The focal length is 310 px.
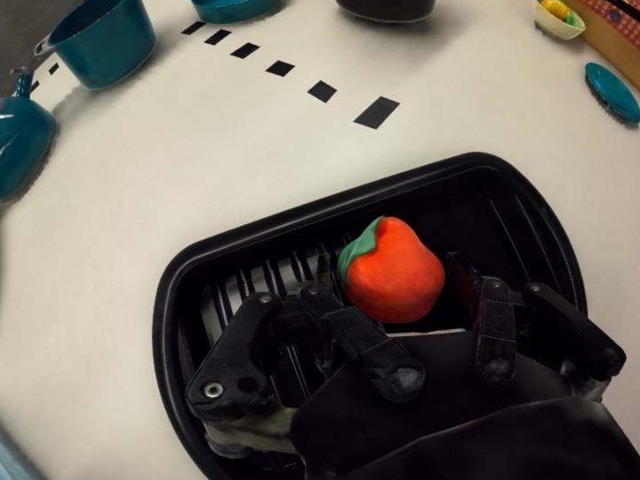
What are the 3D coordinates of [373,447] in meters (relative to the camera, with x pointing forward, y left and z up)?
(0.057, -0.012, -0.046)

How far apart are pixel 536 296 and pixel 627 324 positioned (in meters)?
0.17

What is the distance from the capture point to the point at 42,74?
0.970 feet

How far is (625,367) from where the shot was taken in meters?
0.14

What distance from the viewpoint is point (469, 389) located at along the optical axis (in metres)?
0.07

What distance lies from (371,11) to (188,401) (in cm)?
31.5

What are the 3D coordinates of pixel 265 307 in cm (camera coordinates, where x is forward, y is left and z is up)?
(10.9, 2.0, -2.4)

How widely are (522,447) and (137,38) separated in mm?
379

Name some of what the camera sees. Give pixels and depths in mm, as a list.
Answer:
- cream bowl (542, 20): 255 mm
- teal kettle (33, 131): 206 mm
- teal pot (111, 50): 218 mm
- teal plate (617, 89): 235 mm
- red toy fruit (394, 293): 131 mm

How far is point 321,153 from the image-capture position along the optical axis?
0.21m

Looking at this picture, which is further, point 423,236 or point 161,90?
point 161,90

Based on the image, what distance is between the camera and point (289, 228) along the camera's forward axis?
0.527 ft

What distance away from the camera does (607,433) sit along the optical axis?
1.08 inches

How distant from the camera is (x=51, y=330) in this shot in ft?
0.57

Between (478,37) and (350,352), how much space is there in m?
0.35

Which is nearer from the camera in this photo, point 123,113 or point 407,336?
point 407,336

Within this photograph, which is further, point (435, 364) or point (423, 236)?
point (423, 236)

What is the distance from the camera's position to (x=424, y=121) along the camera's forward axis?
21.9cm
